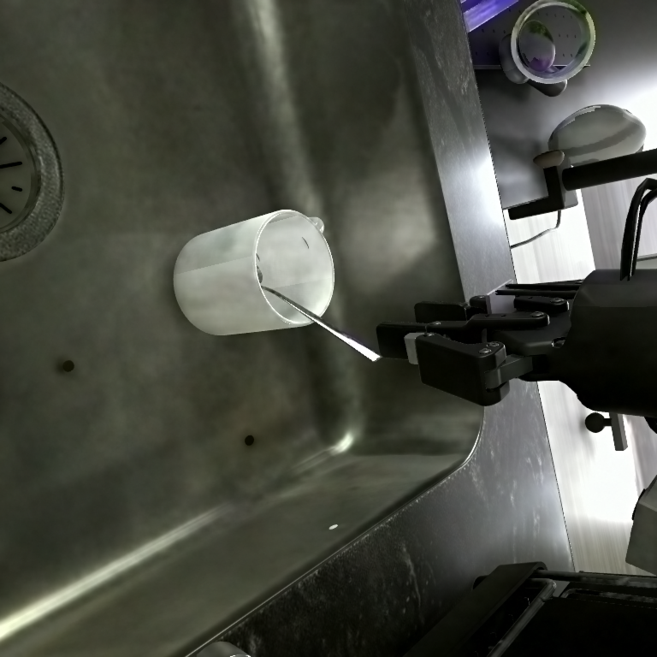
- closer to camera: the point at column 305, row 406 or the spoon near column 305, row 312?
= spoon near column 305, row 312
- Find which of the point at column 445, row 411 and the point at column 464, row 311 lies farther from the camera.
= point at column 445, row 411
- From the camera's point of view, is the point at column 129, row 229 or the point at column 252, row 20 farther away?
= point at column 252, row 20
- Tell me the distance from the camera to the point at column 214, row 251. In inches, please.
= 21.1
